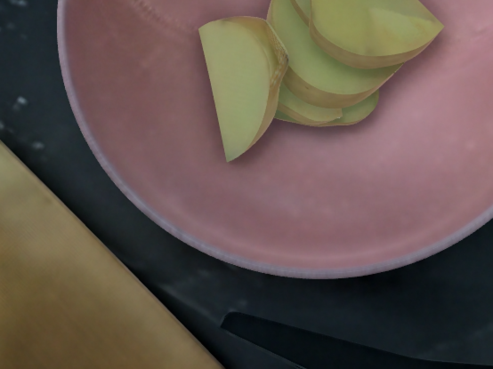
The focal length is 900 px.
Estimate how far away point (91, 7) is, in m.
0.271
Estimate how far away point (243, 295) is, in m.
0.315
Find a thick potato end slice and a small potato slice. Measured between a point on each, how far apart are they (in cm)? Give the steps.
Thick potato end slice: at (250, 65), depth ~ 29.8 cm
Small potato slice: at (310, 115), depth ~ 30.6 cm
Difference across the image ~ 2.6 cm
Depth difference = 30.6 - 29.8 = 0.8 cm
Straight-line distance = sqrt(difference across the image**2 + depth difference**2) = sqrt(2.6**2 + 0.8**2) = 2.7 cm
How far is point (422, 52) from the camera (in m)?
0.318
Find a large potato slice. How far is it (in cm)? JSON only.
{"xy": [342, 6], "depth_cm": 30.1}
